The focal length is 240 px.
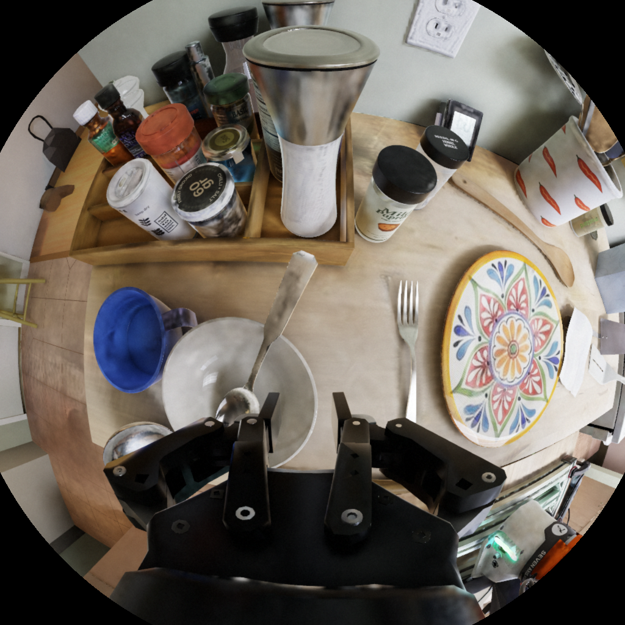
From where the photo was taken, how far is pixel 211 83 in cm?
15.2

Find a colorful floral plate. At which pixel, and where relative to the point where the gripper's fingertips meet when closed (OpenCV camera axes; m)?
(513, 361), offset (0.276, 0.006, 0.099)

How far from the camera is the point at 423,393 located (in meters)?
0.24

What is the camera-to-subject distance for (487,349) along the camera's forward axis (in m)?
0.24

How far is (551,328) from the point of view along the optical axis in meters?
0.24

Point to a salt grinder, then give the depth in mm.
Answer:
(315,172), 151 mm

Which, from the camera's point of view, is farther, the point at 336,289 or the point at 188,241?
the point at 336,289

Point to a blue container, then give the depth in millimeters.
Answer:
[124,351], 230 millimeters

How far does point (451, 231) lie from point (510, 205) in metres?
0.16

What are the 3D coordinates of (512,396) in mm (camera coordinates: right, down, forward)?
(275, 115, 239)

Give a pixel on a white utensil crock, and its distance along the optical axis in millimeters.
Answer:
(554, 202), 214 millimeters

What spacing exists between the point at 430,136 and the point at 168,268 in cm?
31.3

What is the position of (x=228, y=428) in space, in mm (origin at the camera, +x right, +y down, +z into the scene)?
(-39, 54, 100)

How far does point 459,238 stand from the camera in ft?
0.86

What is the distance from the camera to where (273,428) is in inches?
4.48

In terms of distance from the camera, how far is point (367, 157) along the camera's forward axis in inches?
10.68

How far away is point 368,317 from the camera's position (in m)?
0.25

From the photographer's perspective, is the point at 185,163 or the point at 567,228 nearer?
the point at 185,163

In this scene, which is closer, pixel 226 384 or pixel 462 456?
pixel 462 456

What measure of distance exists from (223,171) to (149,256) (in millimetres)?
138

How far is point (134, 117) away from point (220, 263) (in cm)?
22.9

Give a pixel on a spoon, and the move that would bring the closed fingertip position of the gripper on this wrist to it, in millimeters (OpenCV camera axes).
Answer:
[240, 397], offset (-62, 18, 62)
